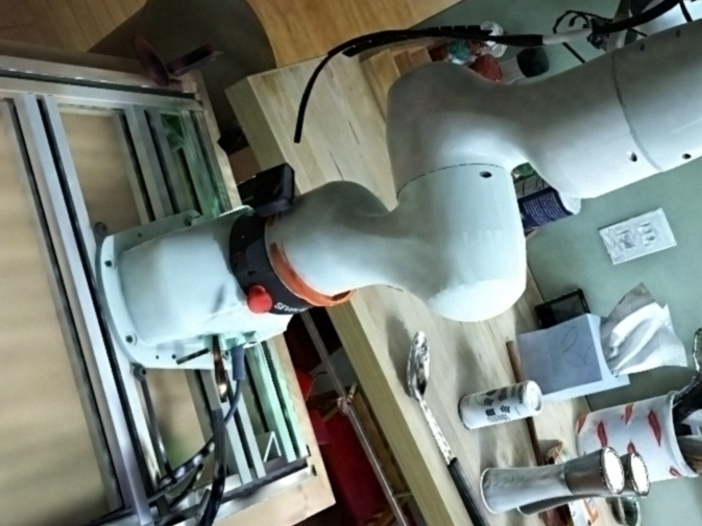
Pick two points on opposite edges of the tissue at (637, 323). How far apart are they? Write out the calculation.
True span ≈ 12.8 cm
Opposite edges: (631, 289), (647, 369)
Span in the image = √((647 - 631)² + (369 - 289)²) = 82 px
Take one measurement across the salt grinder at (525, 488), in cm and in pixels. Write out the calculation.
True span ≈ 5.0 cm
Opposite edges: (522, 467), (528, 503)
Span in the image = √((528 - 522)² + (503 - 467)²) = 36 px
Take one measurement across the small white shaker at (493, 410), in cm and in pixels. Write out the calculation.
True span ≈ 4.7 cm
Opposite edges: (489, 390), (497, 423)
Span in the image = √((497 - 489)² + (423 - 390)²) = 34 px
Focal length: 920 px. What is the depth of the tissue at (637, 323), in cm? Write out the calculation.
Depth = focal length × true span / span in the image = 920 × 12.8 / 82 = 143.6 cm
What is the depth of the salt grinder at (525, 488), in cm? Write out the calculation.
Depth = focal length × true span / span in the image = 920 × 5.0 / 36 = 127.8 cm
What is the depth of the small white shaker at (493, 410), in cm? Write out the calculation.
Depth = focal length × true span / span in the image = 920 × 4.7 / 34 = 127.2 cm
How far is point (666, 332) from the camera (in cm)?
143.3
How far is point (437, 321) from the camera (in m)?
1.33
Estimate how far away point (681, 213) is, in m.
1.49
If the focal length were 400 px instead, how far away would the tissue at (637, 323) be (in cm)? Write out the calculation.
Depth = focal length × true span / span in the image = 400 × 12.8 / 82 = 62.4 cm
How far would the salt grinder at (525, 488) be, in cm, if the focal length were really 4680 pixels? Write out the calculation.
Depth = focal length × true span / span in the image = 4680 × 5.0 / 36 = 650.0 cm
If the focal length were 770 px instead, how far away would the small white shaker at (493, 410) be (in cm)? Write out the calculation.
Depth = focal length × true span / span in the image = 770 × 4.7 / 34 = 106.4 cm
